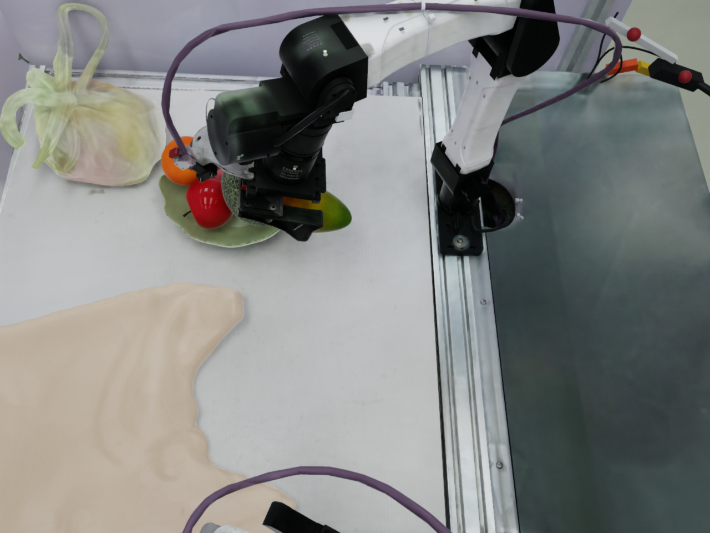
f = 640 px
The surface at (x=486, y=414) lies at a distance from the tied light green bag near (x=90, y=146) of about 0.718 metres.
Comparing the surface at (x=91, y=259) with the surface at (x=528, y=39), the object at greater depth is the surface at (x=91, y=259).
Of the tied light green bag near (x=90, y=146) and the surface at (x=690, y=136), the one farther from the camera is the surface at (x=690, y=136).
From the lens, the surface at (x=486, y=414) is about 0.918 metres away.
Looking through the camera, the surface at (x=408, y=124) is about 1.156 metres away.
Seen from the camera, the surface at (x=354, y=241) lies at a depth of 1.039 metres.
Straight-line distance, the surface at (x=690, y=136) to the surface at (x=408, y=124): 0.518 metres.
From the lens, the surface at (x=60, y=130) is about 0.958 metres away.
